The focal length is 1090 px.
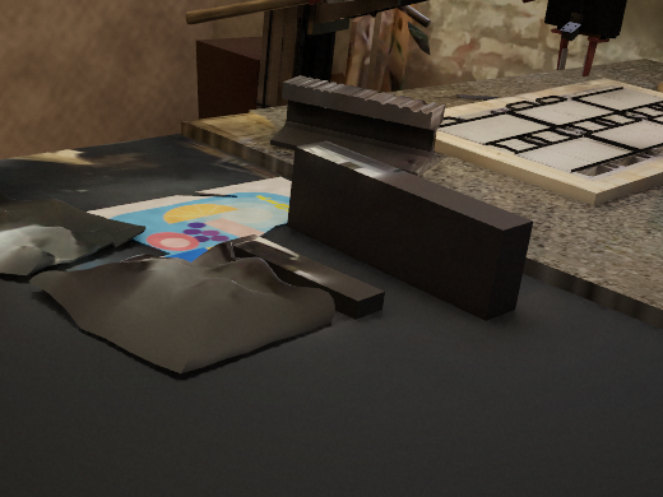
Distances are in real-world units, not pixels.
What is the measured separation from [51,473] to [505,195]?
88.7cm

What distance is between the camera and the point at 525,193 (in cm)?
157.7

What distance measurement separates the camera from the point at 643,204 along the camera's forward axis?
5.196ft

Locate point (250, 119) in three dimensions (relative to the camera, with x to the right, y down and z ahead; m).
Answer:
(-0.133, -0.213, 1.796)

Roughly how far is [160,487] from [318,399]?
20.5cm

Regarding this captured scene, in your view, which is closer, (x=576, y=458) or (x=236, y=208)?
(x=576, y=458)

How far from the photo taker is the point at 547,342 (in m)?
1.17

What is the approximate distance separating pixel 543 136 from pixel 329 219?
1.957 ft

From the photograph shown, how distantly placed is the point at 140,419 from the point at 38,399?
3.74 inches

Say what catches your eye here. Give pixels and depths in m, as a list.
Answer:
- long dark box [421,240]: 1.245 m
- hammer [240,9]: 1.627 m

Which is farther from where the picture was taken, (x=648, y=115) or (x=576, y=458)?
(x=648, y=115)

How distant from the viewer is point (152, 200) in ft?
4.72

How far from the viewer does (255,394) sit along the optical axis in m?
1.00

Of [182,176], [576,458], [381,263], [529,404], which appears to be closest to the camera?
[576,458]

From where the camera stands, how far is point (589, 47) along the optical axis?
211.1 cm

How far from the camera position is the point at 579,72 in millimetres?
2427

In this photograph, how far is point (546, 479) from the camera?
919 mm

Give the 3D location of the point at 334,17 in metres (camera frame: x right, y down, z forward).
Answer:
(0.006, -0.478, 2.278)
